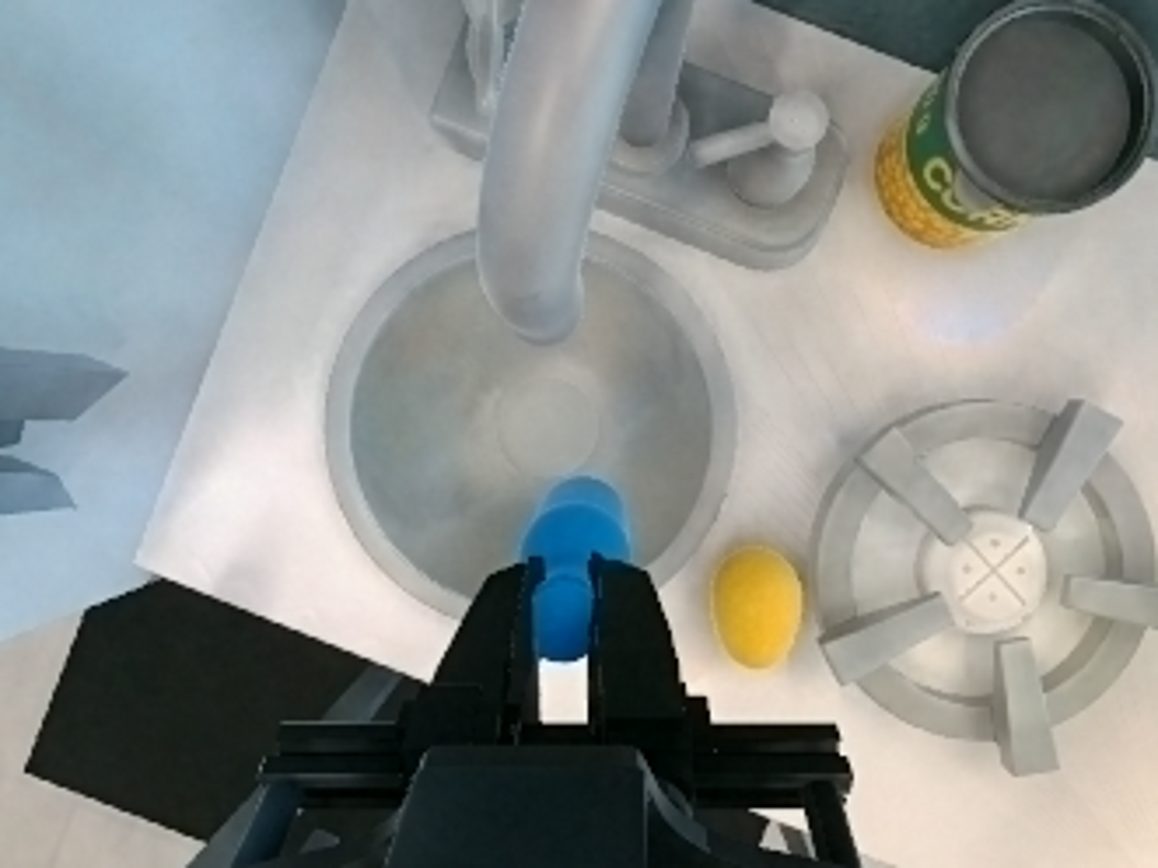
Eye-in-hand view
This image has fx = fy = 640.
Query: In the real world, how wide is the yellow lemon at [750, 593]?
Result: Approx. 3.1 centimeters.
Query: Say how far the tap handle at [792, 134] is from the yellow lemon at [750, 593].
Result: Approx. 14.7 centimeters.
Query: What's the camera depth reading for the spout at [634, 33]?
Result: Approx. 9.1 centimeters.
